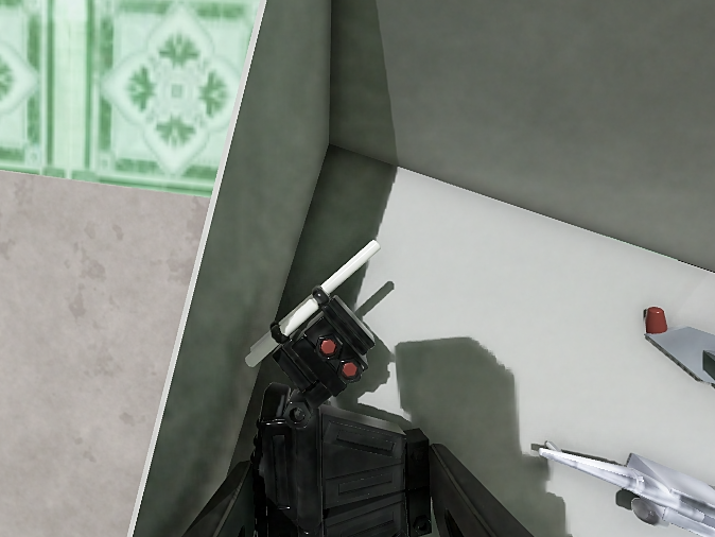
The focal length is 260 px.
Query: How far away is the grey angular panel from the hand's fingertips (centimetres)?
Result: ~13.7 centimetres
